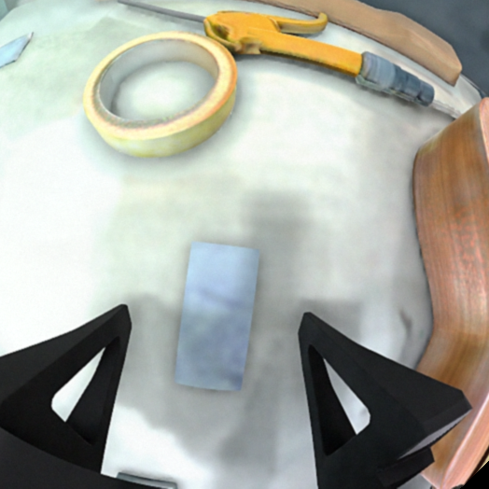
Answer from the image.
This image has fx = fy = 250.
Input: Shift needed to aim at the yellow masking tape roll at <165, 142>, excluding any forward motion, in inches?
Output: 1.1 in left, 2.8 in up
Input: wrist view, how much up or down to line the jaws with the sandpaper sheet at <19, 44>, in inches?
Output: 8.5 in up
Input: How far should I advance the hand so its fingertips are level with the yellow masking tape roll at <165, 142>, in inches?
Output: 2.0 in
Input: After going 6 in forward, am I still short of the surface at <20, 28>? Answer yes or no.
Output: yes
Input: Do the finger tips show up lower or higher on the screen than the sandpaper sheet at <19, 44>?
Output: lower
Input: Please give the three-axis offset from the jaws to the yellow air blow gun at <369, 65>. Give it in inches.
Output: 4.3 in right, 5.3 in up, 3.4 in forward
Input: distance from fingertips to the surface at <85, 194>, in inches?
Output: 4.1 in
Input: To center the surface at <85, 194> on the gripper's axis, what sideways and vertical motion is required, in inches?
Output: 3.1 in left, 1.8 in up
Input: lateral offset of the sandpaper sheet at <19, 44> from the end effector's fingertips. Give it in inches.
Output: 9.7 in left
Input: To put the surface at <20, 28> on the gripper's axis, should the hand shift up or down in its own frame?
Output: up
